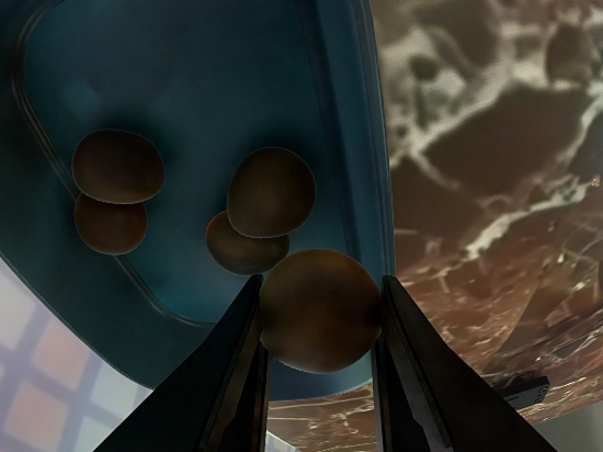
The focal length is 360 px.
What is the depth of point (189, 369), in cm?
6.4
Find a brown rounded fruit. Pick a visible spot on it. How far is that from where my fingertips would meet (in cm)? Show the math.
Where the fingertips would meet: pixel (320, 292), depth ≈ 10.5 cm
Brown rounded fruit: pixel (307, 321), depth ≈ 8.4 cm
Forward = object depth - fingertip depth = 8.4 - 10.5 = -2.1 cm
Right of the fingertips ≈ -0.3 cm
Down from the fingertips ≈ 0.5 cm
Total distance = √(forward² + right² + down²) = √((-2.1)² + (-0.3)² + 0.5²) = 2.2 cm
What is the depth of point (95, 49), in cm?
10.7
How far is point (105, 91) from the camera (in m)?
0.121
